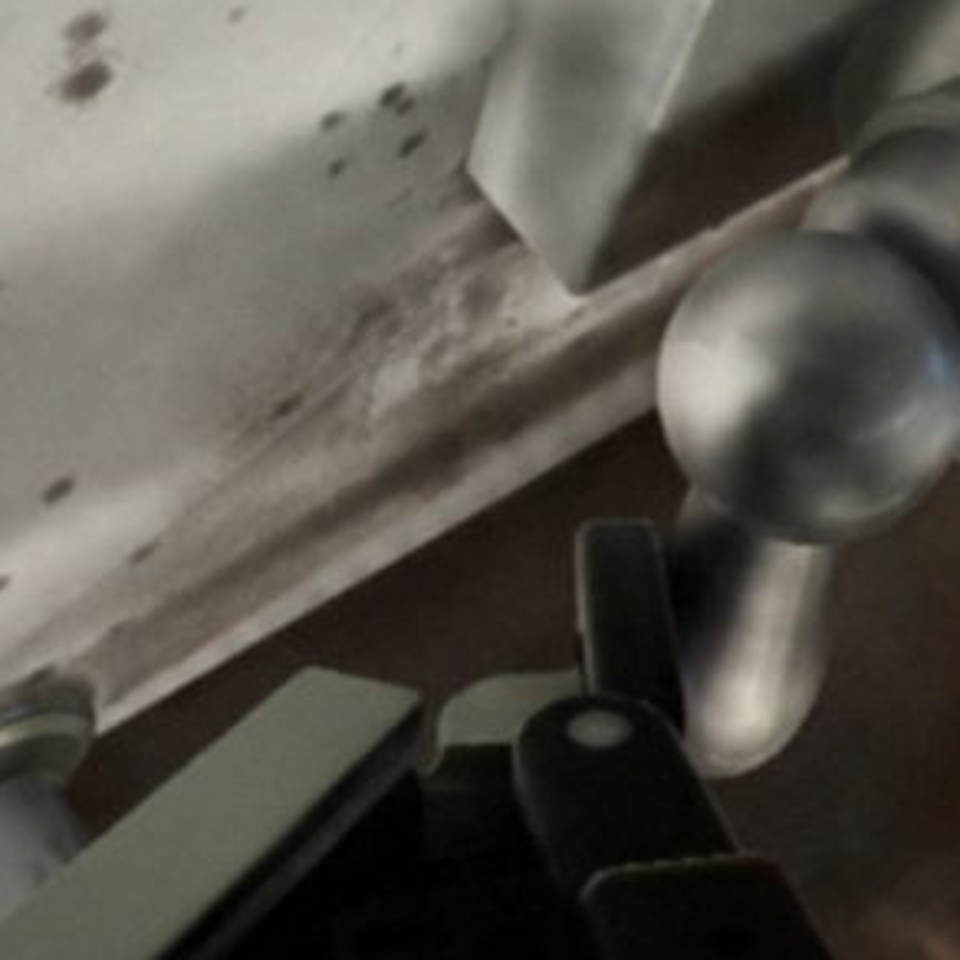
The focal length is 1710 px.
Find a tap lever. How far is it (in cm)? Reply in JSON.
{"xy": [872, 363], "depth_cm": 12.3}
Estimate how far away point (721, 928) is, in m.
0.093
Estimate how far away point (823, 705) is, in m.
0.269
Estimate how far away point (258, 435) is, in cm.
18.8
